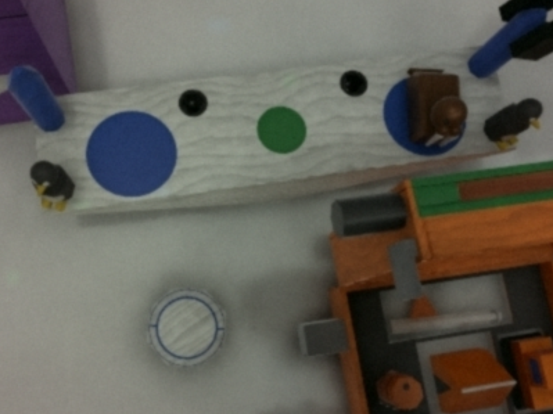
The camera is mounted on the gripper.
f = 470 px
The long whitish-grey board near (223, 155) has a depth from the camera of 222 mm.
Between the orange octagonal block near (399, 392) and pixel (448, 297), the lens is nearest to the orange octagonal block near (399, 392).
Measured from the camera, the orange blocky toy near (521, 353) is 251 mm away.
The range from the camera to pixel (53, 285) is 234 mm.
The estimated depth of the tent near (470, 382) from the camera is 235 mm.
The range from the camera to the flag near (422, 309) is 258 mm.
